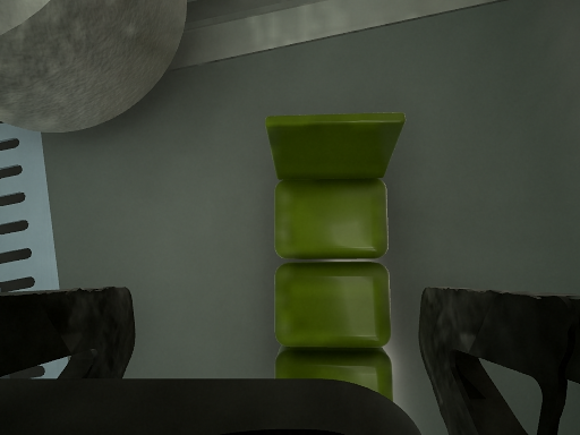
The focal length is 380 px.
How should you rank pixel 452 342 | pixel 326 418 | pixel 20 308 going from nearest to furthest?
pixel 326 418 < pixel 20 308 < pixel 452 342

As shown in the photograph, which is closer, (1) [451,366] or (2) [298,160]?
(1) [451,366]

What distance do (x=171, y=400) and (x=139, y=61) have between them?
119 mm

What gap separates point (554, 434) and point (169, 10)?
0.134 m

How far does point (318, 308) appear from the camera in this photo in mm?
110

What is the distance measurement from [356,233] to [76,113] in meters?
0.092

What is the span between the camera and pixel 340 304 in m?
0.110

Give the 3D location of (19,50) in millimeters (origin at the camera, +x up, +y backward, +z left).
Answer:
(39, -90, 63)

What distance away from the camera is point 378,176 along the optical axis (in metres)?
0.112

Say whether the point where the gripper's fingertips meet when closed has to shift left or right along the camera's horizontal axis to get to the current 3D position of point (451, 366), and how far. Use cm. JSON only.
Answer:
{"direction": "right", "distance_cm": 3.7}

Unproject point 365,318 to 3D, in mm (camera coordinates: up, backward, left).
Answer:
(-29, -109, -21)

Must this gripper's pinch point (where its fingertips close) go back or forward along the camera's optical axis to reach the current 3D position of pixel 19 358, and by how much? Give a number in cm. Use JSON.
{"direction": "back", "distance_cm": 4.1}

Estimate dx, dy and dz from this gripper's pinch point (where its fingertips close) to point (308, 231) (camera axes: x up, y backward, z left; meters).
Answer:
(0.021, -0.013, -0.009)

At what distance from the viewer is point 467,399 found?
7.5cm

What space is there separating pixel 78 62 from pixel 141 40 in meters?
0.020

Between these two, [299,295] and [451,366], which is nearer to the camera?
[451,366]

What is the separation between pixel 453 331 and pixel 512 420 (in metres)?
0.018

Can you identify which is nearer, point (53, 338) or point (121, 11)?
point (53, 338)

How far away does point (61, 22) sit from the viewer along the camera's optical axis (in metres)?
0.090

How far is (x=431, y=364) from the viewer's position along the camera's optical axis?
90 millimetres

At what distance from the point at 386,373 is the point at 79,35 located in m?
0.118

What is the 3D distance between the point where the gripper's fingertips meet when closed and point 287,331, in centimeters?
1.4

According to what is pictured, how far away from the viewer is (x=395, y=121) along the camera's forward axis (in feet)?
0.283

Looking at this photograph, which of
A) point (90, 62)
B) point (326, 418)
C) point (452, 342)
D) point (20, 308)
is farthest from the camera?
point (90, 62)

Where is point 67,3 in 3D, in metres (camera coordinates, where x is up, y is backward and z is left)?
(0.049, -0.089, 0.051)

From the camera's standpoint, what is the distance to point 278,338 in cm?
11.1

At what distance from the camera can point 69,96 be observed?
10.8 centimetres
